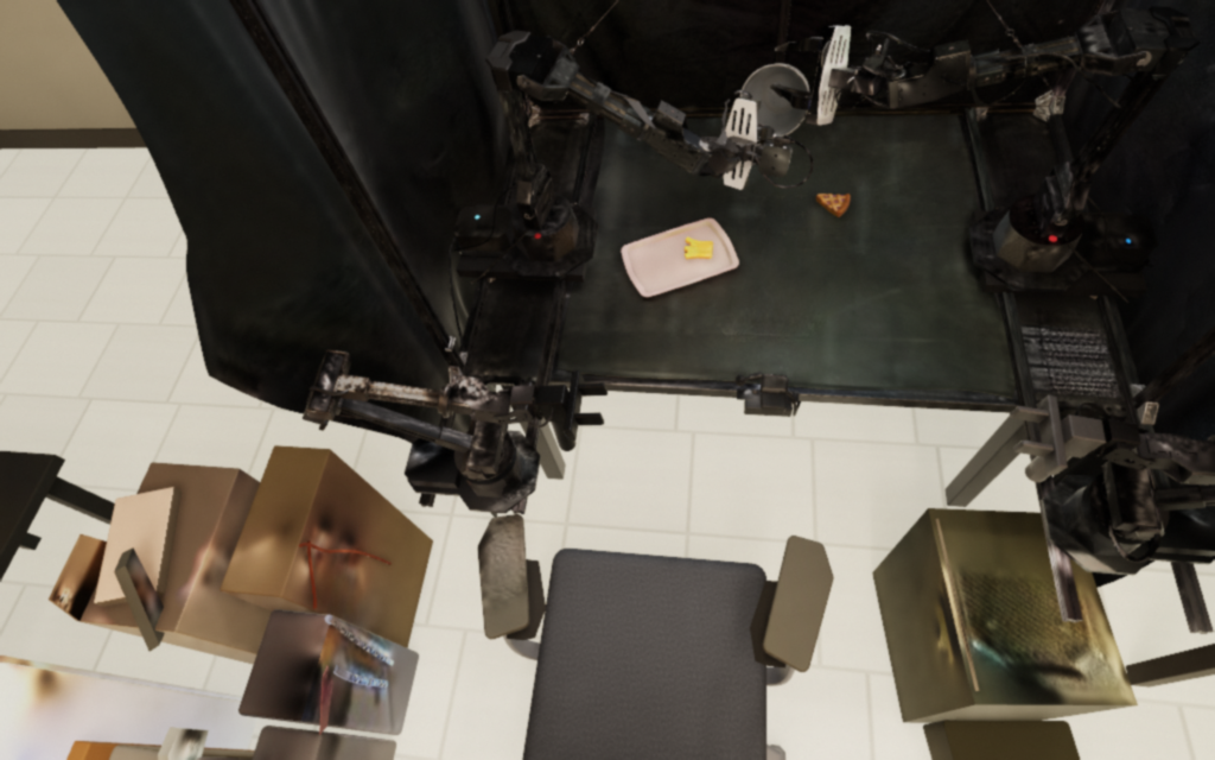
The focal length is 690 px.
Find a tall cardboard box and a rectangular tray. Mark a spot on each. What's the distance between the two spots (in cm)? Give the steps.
Tall cardboard box: pixel (348, 555), depth ≈ 151.9 cm
Rectangular tray: pixel (657, 260), depth ≈ 143.9 cm
Gap in the image plane ≈ 92.9 cm
Depth gap = 151.9 - 143.9 = 8.0 cm
Straight-line distance = sqrt(gap in the image plane^2 + depth gap^2) = sqrt(92.9^2 + 8.0^2) = 93.2 cm
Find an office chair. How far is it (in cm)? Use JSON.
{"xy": [698, 673], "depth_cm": 133.6}
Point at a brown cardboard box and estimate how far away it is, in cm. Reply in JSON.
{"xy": [217, 498], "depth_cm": 133.6}
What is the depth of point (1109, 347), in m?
1.23
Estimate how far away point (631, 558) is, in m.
1.47
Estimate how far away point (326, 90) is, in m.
1.04
